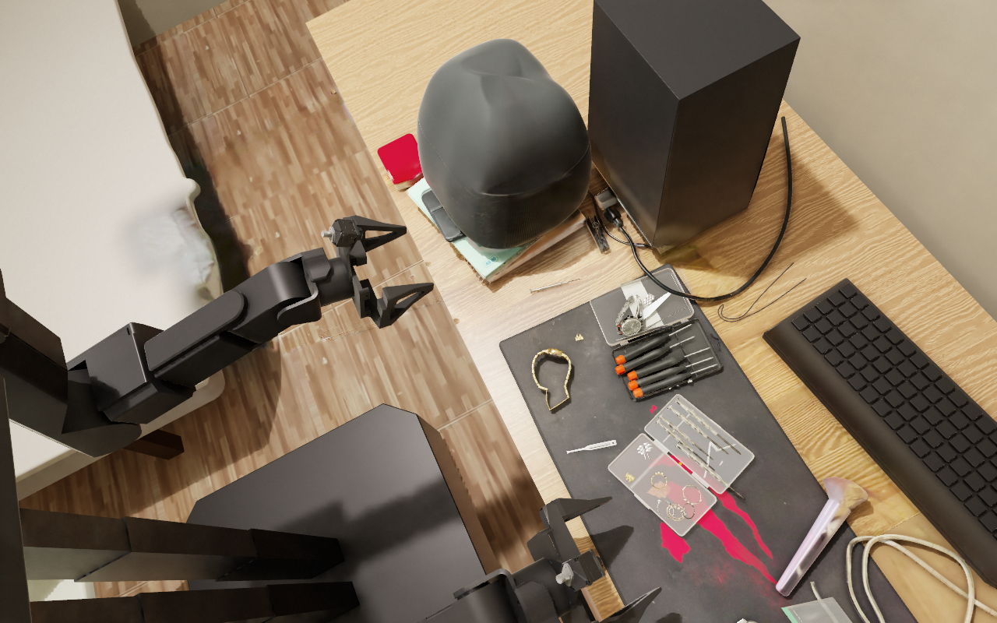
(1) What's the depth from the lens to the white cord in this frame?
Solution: 678 millimetres
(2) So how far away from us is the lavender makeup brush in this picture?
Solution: 677 millimetres
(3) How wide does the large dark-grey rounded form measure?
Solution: 230 millimetres
